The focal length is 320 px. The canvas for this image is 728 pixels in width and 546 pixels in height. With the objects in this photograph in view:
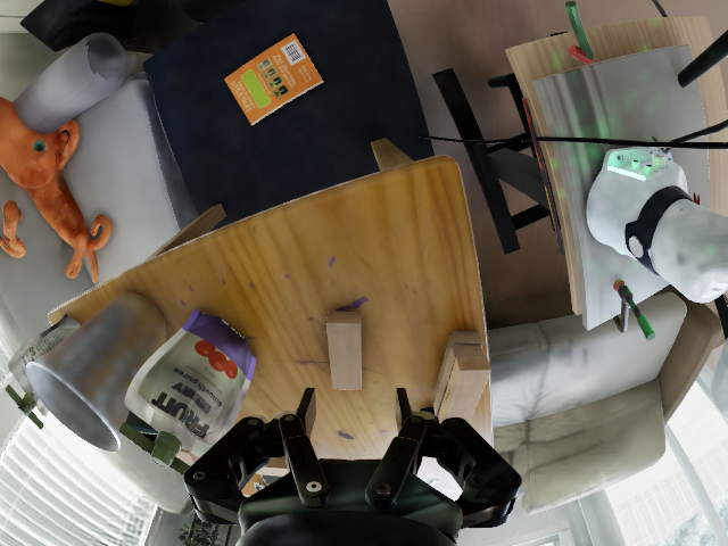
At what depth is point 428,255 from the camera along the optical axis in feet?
0.726

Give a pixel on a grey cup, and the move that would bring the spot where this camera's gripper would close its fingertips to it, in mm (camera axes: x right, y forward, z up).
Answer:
(107, 360), offset (-180, -28, 21)

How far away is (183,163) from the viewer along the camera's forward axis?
27.66 inches

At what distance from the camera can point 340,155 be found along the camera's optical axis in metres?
0.697

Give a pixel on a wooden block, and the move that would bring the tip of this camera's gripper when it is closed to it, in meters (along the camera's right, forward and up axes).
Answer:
(349, 371), offset (-0.006, 0.054, 0.003)

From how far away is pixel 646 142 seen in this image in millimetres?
222

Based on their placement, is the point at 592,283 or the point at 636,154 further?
the point at 592,283

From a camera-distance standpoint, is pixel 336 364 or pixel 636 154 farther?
pixel 636 154

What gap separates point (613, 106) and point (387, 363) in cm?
49.3

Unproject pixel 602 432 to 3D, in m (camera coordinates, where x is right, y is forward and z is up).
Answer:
(1.197, 1.162, -0.803)

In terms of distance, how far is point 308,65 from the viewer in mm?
593

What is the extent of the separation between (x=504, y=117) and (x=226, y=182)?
986mm

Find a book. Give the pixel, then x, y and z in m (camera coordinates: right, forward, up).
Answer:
(279,71), at (-0.187, 0.598, 0.447)

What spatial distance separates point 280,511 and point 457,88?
39.88 inches

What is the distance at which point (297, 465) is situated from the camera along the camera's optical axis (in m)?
0.112

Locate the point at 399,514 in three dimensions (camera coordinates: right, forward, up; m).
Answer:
(0.013, 0.092, -0.087)

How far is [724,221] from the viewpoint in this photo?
0.597 feet

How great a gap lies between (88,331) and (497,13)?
1379mm

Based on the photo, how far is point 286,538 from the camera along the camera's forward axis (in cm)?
6.0

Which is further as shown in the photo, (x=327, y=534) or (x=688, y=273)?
(x=688, y=273)
